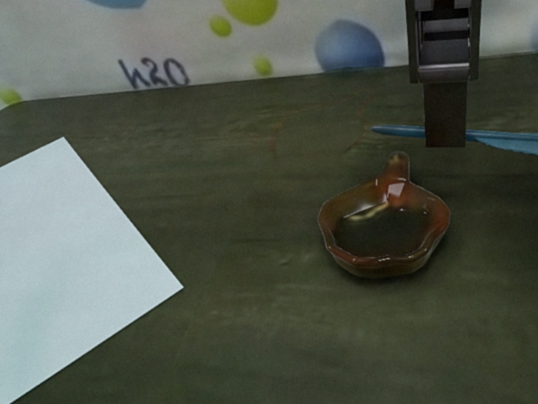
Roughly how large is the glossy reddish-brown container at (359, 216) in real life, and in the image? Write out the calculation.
True size ~ 7.3 cm
Edge pixels: (336, 262), (429, 192)
Apparent size = sqrt((429 - 336)**2 + (262 - 192)**2) = 116 px
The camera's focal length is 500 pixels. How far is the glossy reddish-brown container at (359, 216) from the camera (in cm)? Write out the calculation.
Depth = focal length * true size / apparent size = 500 * 7.3 / 116 = 31.5 cm
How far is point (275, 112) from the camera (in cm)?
47.5
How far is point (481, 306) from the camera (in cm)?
26.4
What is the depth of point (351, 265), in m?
0.287
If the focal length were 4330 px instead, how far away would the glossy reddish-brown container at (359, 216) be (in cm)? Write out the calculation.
Depth = focal length * true size / apparent size = 4330 * 7.3 / 116 = 272.5 cm
